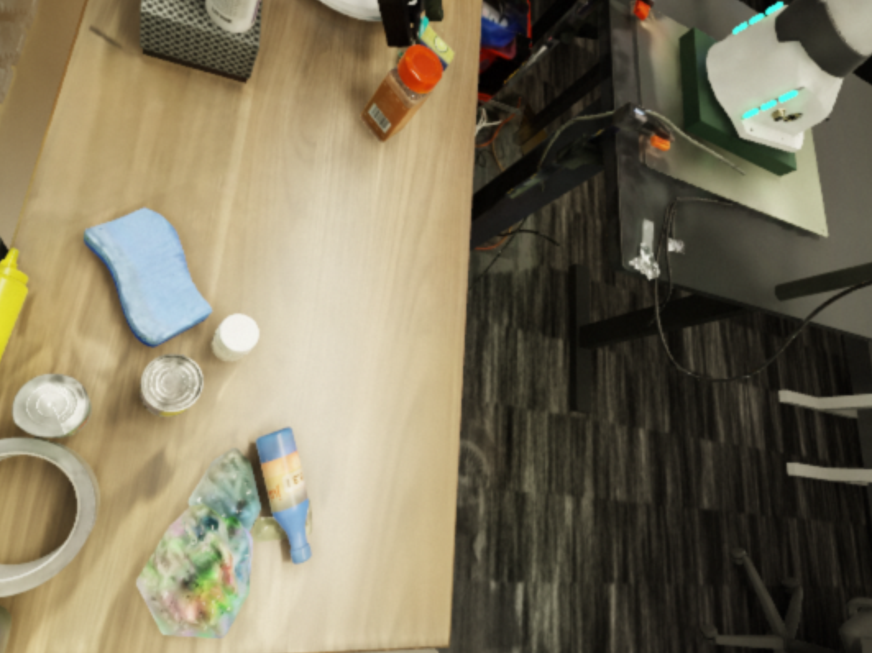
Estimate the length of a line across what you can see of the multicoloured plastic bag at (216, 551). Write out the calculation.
True size ≈ 8.2 cm
Edges: (172, 523), (250, 573)
Size in the image = √((250 − 172)² + (573 − 523)²) = 93 px
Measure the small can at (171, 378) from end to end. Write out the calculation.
True size ≈ 5.2 cm
Edges: (171, 354), (171, 416)
Size in the image = 416 − 354 = 62 px
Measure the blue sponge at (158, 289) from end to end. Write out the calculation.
True size ≈ 11.2 cm
Edges: (120, 218), (181, 333)
Size in the image = √((181 − 120)² + (333 − 218)²) = 130 px
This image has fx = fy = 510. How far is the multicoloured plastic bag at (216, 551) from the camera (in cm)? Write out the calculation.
Distance from the camera = focal length × true size / size in the image = 510 × 8.2 / 93 = 45.0 cm
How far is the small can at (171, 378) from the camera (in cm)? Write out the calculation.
Distance from the camera = focal length × true size / size in the image = 510 × 5.2 / 62 = 42.8 cm
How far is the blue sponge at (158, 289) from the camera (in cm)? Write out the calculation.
Distance from the camera = focal length × true size / size in the image = 510 × 11.2 / 130 = 43.9 cm
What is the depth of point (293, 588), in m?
0.47
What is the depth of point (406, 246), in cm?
59.4
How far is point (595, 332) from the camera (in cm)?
200.5
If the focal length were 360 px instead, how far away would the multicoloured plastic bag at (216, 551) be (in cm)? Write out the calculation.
Distance from the camera = focal length × true size / size in the image = 360 × 8.2 / 93 = 31.7 cm
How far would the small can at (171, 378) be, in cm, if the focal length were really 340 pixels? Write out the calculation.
Distance from the camera = focal length × true size / size in the image = 340 × 5.2 / 62 = 28.5 cm
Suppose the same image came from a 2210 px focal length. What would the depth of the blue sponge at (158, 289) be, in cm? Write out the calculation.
Distance from the camera = focal length × true size / size in the image = 2210 × 11.2 / 130 = 190.4 cm
